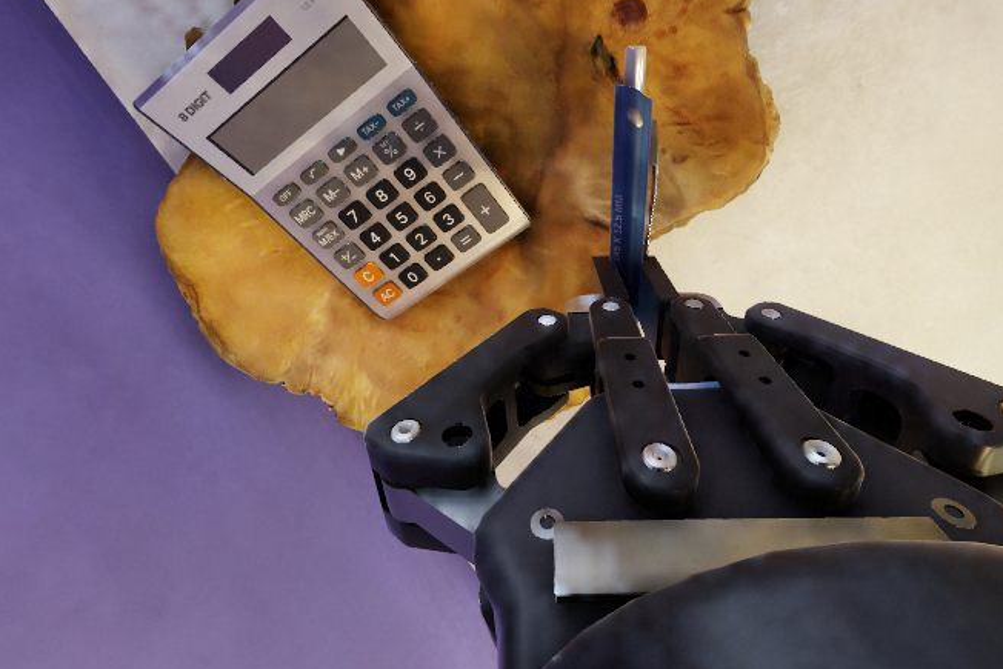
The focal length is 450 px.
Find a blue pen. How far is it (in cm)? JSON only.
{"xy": [633, 140], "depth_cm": 13.6}
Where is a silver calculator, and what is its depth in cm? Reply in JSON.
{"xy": [268, 93], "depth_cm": 18.6}
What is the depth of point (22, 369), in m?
0.185
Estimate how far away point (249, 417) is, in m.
0.271
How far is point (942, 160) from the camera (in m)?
0.232
